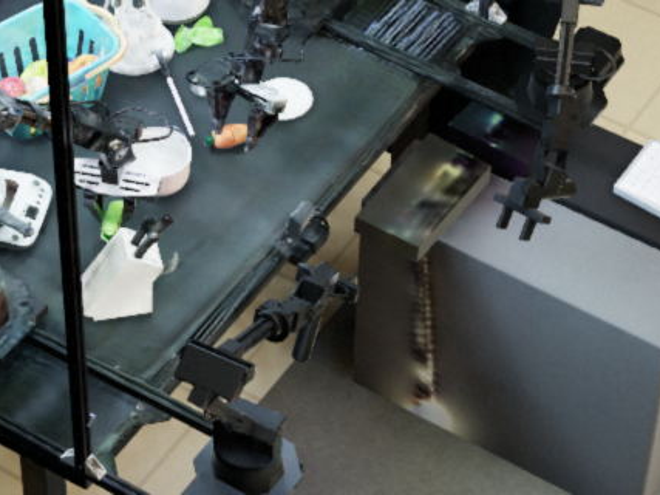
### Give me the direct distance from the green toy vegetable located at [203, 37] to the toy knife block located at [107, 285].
~0.65 metres

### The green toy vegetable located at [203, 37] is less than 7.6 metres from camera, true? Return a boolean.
True

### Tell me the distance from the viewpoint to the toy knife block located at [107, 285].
~4.18 metres

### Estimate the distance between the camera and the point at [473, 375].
~4.92 metres

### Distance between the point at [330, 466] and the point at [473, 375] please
~0.33 metres

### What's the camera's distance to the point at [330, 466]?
~5.01 metres

